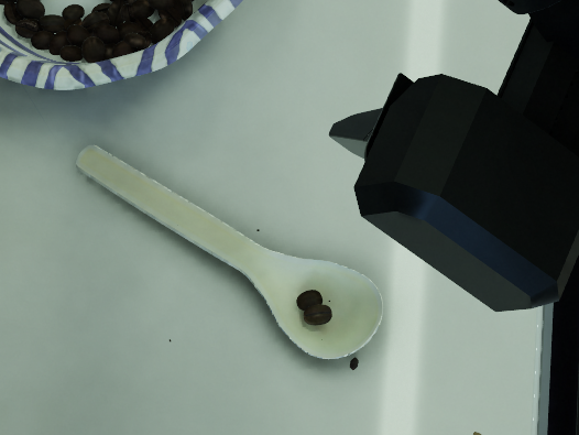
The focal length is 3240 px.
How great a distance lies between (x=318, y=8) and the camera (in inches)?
50.68

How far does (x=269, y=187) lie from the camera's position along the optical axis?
125.7cm

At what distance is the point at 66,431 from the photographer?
1.23 meters

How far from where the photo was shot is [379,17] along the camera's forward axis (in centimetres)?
128.1

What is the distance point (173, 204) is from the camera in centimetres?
125.2

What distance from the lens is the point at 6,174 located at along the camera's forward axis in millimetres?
1277

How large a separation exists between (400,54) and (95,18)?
12.3 centimetres

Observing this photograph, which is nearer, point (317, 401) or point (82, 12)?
point (317, 401)

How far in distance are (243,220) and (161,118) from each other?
0.188ft

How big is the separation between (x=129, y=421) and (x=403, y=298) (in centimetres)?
11.4

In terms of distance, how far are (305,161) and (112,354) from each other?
0.350 ft

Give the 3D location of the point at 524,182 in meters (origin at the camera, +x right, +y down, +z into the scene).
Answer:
(0.062, -0.009, 0.852)

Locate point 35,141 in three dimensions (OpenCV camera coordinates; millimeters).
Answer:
(-100, -30, 1281)

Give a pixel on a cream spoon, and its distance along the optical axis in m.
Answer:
[275, 274], 1.232 m

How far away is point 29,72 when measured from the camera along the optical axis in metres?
1.25

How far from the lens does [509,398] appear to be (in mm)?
1206
